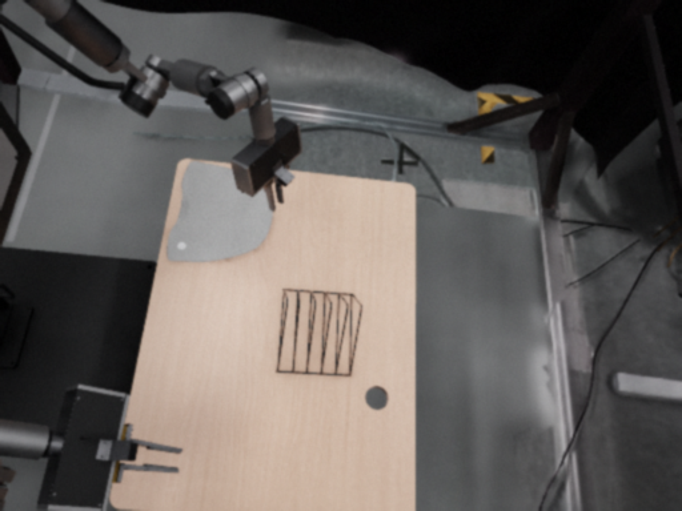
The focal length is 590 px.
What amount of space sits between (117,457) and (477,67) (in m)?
2.152

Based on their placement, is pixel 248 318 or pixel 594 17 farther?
pixel 594 17

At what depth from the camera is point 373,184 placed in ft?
4.861

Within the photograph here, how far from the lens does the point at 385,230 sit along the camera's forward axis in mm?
1430

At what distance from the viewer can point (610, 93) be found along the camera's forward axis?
2221mm

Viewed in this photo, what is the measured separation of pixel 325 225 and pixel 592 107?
147.8 cm

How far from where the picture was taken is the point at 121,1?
244.0 centimetres

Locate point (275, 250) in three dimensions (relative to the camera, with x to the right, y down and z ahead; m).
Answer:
(-0.155, -0.011, 1.373)

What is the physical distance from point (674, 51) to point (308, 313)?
1561 mm

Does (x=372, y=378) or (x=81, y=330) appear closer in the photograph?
(x=372, y=378)

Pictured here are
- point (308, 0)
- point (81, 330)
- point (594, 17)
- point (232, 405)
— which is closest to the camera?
point (232, 405)

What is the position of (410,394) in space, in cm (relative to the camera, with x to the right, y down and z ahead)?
(15.2, 30.3, 127.2)

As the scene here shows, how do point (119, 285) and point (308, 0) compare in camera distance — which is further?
point (308, 0)

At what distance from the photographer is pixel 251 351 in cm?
126.8

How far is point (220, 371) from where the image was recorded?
124.3 centimetres

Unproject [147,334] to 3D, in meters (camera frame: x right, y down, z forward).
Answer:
(-0.416, 0.170, 1.257)

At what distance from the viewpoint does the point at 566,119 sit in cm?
216.8

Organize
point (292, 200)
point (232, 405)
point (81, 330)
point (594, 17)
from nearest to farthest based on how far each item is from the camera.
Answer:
point (232, 405), point (292, 200), point (81, 330), point (594, 17)

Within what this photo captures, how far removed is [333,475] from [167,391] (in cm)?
38.3

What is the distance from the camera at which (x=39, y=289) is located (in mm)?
1592

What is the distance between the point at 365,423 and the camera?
1.234 meters

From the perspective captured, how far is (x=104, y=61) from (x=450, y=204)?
1463mm

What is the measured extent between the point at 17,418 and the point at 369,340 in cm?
90.4
